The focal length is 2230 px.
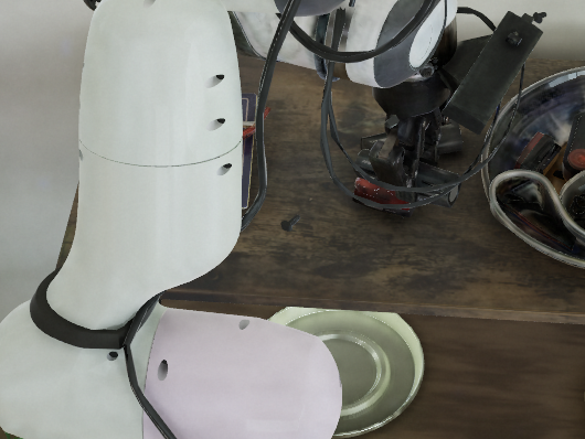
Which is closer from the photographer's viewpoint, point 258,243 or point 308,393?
point 308,393

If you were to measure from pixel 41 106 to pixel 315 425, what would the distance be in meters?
1.094

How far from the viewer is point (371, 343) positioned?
2547 mm

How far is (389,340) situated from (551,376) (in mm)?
191

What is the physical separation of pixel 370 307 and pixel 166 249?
0.707 m

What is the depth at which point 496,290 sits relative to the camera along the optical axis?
2160 mm

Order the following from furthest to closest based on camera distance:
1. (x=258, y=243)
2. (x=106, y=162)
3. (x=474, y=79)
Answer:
(x=258, y=243)
(x=474, y=79)
(x=106, y=162)

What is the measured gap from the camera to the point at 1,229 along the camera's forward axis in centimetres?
271.5

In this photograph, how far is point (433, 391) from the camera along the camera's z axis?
2.506 metres

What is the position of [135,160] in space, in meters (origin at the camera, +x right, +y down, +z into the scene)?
(-0.103, -0.039, 1.454)

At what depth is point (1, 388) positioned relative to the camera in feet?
5.112

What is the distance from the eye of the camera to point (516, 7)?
2351mm

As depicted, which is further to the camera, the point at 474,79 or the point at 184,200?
the point at 474,79

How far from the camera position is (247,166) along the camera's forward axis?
226.0cm

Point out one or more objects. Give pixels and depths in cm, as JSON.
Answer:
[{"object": "lamp", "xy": [535, 157], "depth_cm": 222.6}]

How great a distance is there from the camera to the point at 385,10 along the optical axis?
1842mm

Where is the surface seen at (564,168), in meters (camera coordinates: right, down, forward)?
(0.272, -0.051, 2.222)

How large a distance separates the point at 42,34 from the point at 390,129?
1.863 ft
